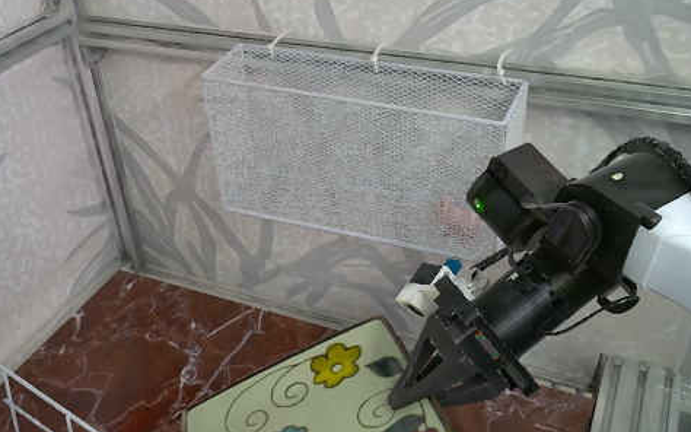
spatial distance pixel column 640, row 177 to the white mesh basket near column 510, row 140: 23 cm.
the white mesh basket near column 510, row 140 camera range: 74 cm.
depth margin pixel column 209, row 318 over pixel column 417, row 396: 46 cm.
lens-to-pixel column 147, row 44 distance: 95 cm.
